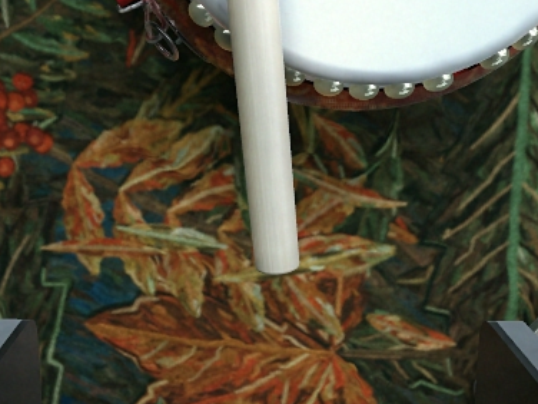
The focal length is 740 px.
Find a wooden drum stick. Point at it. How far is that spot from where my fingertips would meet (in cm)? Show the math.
Where the fingertips would meet: at (256, 352), depth ≈ 15.1 cm
Wooden drum stick: at (253, 29), depth ≈ 22.8 cm
Forward = object depth - fingertip depth = 22.8 - 15.1 = 7.7 cm
Right of the fingertips ≈ 0.2 cm
Down from the fingertips ≈ -8.2 cm
Distance = sqrt(forward^2 + right^2 + down^2) = sqrt(7.7^2 + 0.2^2 + (-8.2)^2) = 11.3 cm
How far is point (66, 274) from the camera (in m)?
0.384
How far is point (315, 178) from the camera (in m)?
0.371
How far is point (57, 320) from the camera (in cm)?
39.0
